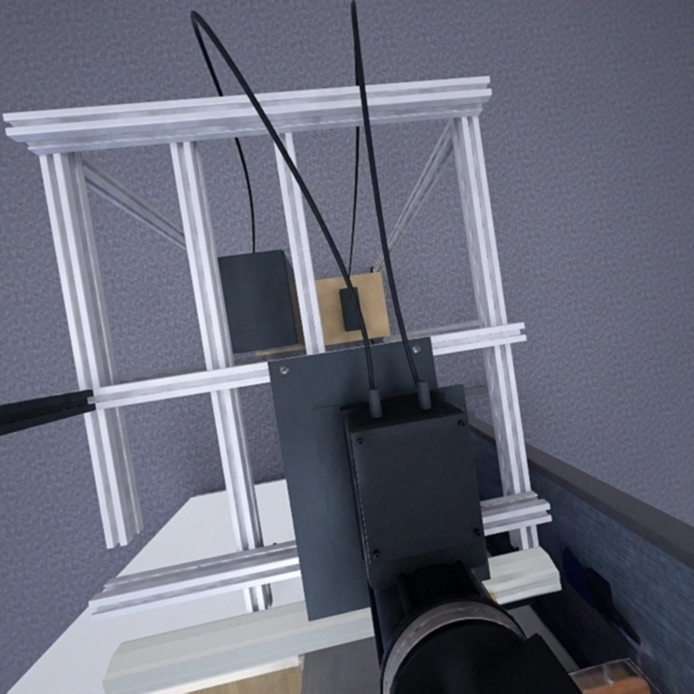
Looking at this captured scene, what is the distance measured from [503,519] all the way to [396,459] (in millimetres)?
177

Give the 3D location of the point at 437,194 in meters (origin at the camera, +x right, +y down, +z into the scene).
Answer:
(0.358, -0.600, 0.820)

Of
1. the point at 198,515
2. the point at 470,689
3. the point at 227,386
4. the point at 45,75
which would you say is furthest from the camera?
the point at 45,75

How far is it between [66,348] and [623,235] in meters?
2.207

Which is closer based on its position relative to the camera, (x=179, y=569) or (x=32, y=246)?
(x=179, y=569)

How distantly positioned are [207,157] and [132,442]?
42.31 inches

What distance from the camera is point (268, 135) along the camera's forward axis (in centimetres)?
77.8

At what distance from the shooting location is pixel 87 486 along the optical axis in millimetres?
745

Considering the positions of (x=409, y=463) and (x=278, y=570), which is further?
(x=278, y=570)

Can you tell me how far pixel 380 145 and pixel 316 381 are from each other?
1024mm

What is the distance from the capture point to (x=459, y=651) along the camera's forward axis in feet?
0.377

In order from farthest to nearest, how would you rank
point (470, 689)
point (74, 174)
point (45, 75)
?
point (45, 75)
point (74, 174)
point (470, 689)

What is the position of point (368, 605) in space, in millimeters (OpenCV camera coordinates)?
(21, 252, 203)

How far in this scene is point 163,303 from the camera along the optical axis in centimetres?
75.8

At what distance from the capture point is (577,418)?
86.2 centimetres

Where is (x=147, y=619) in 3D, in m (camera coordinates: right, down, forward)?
(-0.375, 0.512, 0.391)

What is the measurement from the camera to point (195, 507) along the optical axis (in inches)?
26.89

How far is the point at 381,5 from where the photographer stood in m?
0.802

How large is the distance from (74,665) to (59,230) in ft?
2.211

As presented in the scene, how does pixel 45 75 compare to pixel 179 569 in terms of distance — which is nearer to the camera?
pixel 179 569

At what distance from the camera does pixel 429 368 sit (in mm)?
208

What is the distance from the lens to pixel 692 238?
2.922ft

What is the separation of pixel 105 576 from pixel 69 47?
1.886 m
